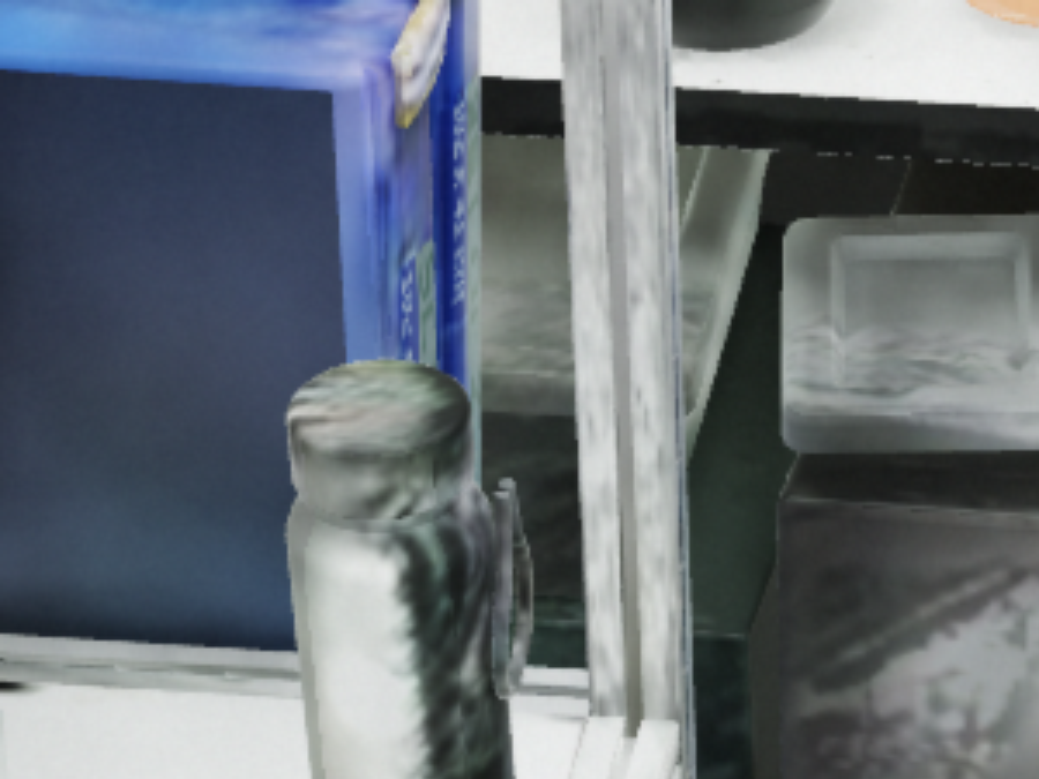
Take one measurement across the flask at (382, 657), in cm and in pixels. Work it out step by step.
Actual size ≈ 9.2 cm
Endpoints: (297, 657), (525, 657)
Apparent size = 525 − 297 = 228 px
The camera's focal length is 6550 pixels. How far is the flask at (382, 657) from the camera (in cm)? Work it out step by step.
Distance from the camera = focal length × actual size ÷ apparent size = 6550 × 9.2 ÷ 228 = 264.3 cm
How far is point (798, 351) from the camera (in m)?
3.123
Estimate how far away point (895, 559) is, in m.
3.090
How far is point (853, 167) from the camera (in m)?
4.629
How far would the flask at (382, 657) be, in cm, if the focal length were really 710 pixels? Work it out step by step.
Distance from the camera = focal length × actual size ÷ apparent size = 710 × 9.2 ÷ 228 = 28.6 cm
